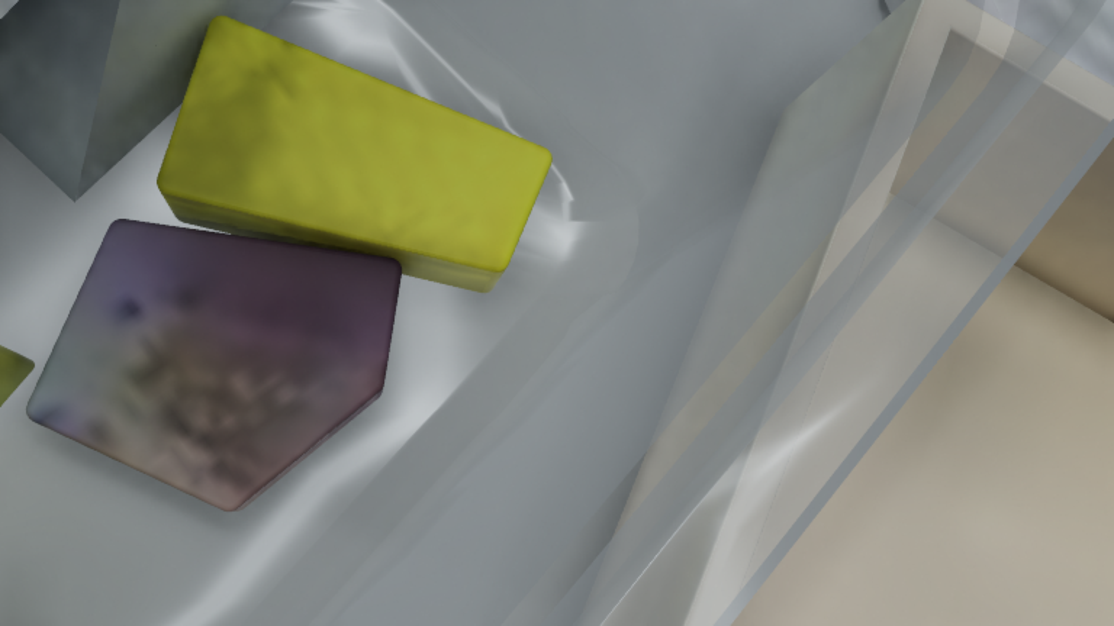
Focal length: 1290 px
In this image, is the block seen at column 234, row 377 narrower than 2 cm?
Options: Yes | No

No

